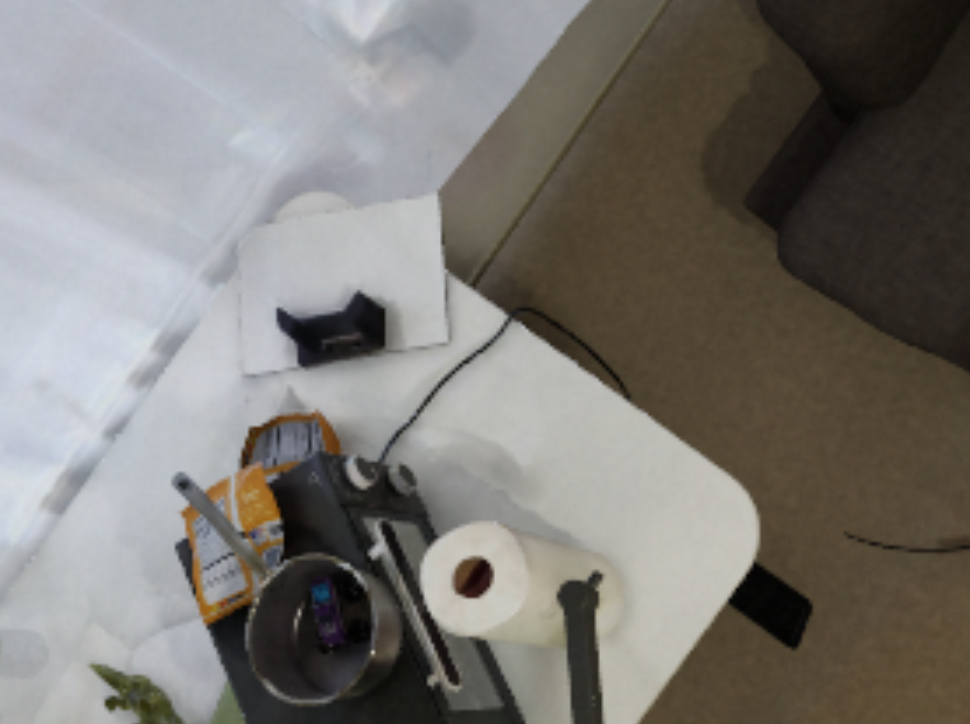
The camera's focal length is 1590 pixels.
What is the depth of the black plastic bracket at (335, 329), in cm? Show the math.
Real size ≈ 12.3 cm
Opposite edges: (294, 339), (385, 319)
Apparent size = √((385 − 294)² + (339 − 319)²) = 93 px
Distance from the camera = focal length × real size ÷ apparent size = 1590 × 12.3 ÷ 93 = 210.3 cm
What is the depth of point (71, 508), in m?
2.12
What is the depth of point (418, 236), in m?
2.00
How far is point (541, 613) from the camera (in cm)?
161.1
